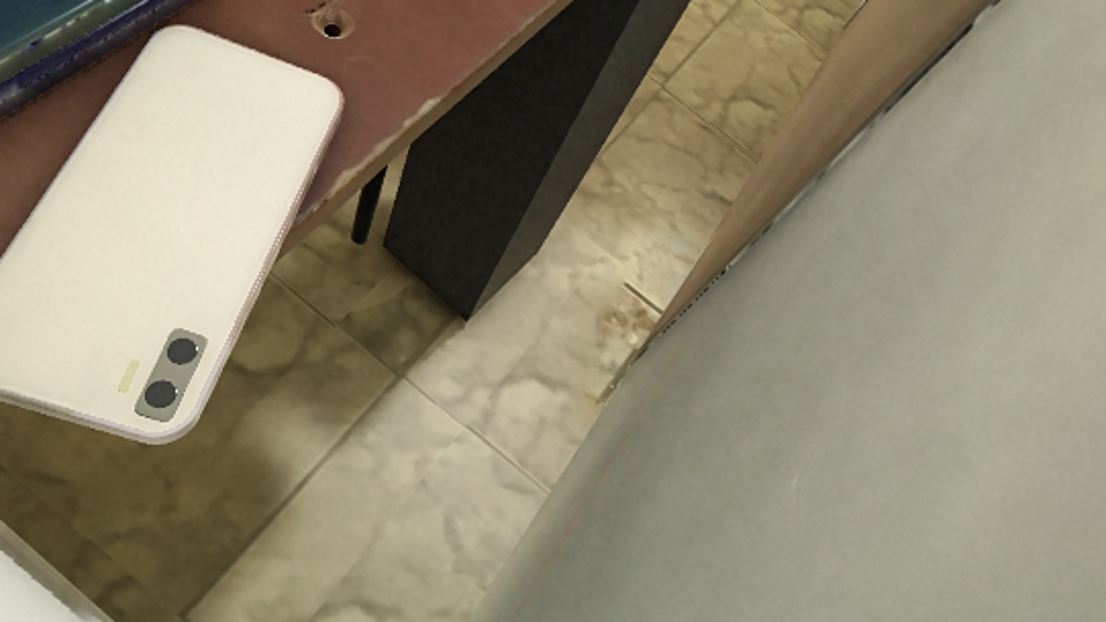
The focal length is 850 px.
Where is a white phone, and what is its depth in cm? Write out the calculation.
Position in the image: (68, 341)
Edge pixels: (48, 187), (261, 289)
Span in pixels = sqrt((261 - 48)^2 + (289 - 187)^2) = 236 px
Physical span: about 6.5 cm
Distance = focal length * physical span / span in pixels = 850 * 6.5 / 236 = 23.4 cm
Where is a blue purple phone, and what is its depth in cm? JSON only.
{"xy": [119, 31], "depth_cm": 27.1}
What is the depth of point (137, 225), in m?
0.242
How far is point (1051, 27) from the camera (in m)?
0.393
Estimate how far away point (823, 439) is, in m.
0.311
